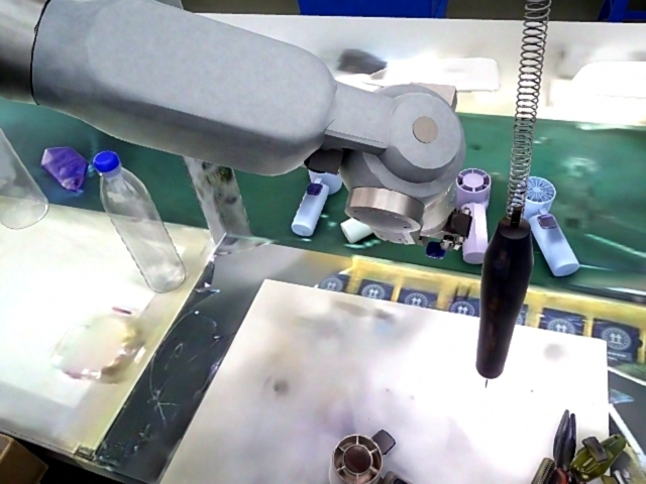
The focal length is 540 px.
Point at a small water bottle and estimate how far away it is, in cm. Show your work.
Location: (124, 207)
Edge pixels: (121, 238), (160, 218)
Size in the image = √((160 - 121)² + (238 - 218)²) = 44 px
Actual size ≈ 5.7 cm
Distance from the camera = focal length × actual size / size in the image = 540 × 5.7 / 44 = 70.0 cm
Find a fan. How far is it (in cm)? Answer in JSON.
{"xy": [311, 205], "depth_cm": 86.2}
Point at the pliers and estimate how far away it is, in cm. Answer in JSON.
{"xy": [566, 447], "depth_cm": 57.4}
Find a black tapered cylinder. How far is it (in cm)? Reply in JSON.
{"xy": [507, 251], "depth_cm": 38.0}
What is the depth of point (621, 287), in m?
0.72
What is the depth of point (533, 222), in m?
0.78
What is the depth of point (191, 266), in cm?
84.6
